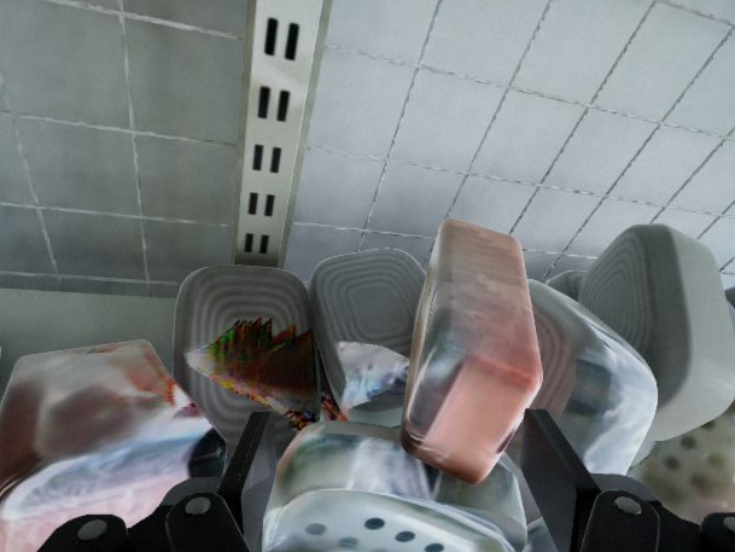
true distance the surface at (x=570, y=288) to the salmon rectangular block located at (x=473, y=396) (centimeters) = 21.4
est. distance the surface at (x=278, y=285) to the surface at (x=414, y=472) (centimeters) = 14.4
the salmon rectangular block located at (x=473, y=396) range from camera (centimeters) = 19.0
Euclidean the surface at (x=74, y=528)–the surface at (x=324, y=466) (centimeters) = 14.2
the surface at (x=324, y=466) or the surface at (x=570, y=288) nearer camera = surface at (x=324, y=466)
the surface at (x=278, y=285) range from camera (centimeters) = 30.9
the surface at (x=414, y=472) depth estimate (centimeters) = 22.9
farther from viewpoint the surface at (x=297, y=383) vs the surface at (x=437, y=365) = surface at (x=297, y=383)
